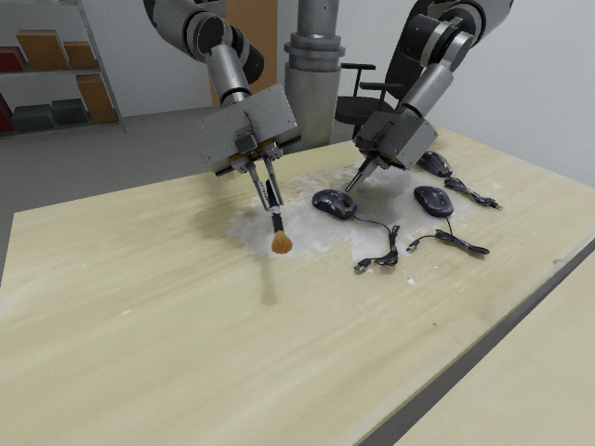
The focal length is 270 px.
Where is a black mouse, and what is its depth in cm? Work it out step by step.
Position in the image: (344, 211)
Endpoints: (315, 193), (355, 212)
Size in pixels = sqrt((355 - 315)**2 + (212 - 193)**2) = 44 px
Actual size ~ 9.5 cm
Depth = focal length * actual size / size in pixels = 270 * 9.5 / 44 = 58.3 cm
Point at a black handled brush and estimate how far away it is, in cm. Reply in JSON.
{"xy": [277, 245], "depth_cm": 33.1}
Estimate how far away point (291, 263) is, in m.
0.460
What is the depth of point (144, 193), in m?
0.590
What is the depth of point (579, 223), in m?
0.592
